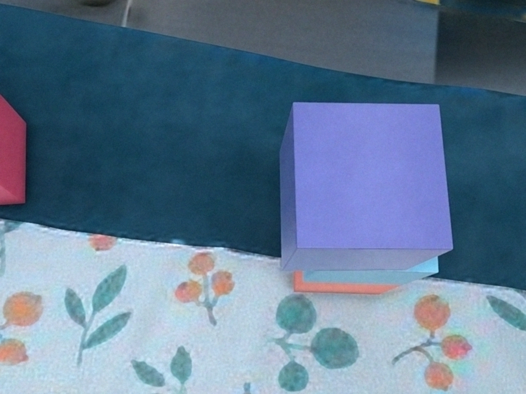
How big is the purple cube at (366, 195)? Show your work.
Real size ≈ 8.9 cm
Endpoints: (365, 103), (367, 270)
Apparent size = √((367 − 365)² + (270 − 103)²) = 167 px
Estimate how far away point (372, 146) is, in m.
0.26
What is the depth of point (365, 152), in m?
0.26
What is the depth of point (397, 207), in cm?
25.7
